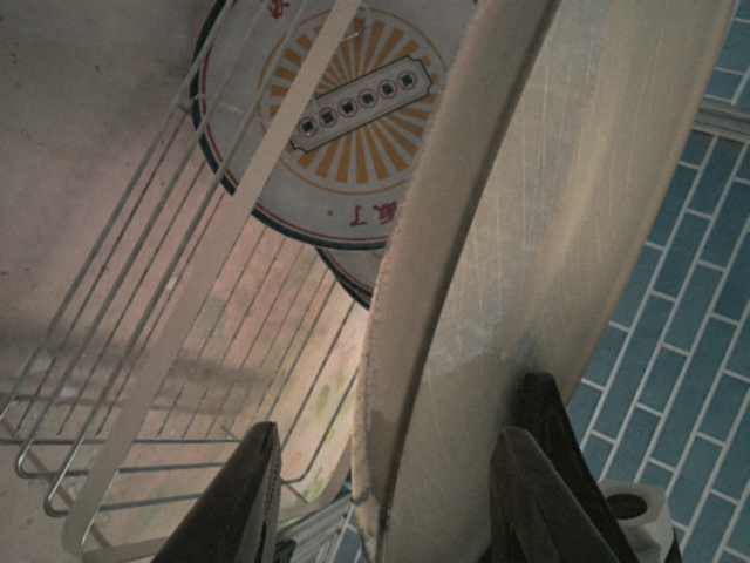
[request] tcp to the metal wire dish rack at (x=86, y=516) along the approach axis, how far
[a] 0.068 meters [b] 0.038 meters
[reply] a
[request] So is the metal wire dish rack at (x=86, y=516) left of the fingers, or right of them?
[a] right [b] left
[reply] b
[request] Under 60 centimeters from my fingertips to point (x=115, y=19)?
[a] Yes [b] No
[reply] a
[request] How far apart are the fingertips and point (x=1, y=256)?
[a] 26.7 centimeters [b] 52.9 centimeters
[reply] a
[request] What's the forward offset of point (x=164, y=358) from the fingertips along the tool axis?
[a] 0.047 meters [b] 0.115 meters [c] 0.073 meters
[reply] b
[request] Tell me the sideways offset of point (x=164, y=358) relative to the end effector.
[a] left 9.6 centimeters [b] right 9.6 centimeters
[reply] a
